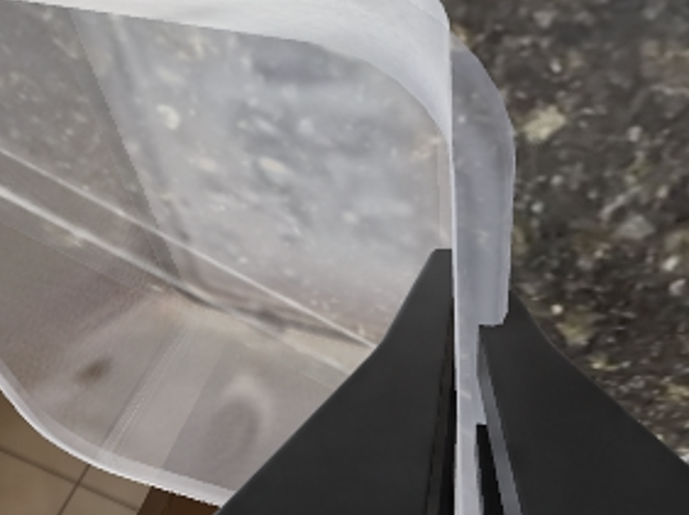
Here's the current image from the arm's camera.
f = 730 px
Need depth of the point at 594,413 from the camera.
Approximately 6.6 cm
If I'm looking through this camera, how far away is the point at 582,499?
Approximately 5.5 cm
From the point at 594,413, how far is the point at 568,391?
Approximately 0.4 cm
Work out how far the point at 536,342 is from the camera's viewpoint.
Approximately 7.9 cm
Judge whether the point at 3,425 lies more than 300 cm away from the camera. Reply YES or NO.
NO
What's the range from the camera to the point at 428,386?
Approximately 7.3 cm
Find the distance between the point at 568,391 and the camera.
Approximately 6.9 cm
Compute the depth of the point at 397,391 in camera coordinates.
Approximately 7.2 cm
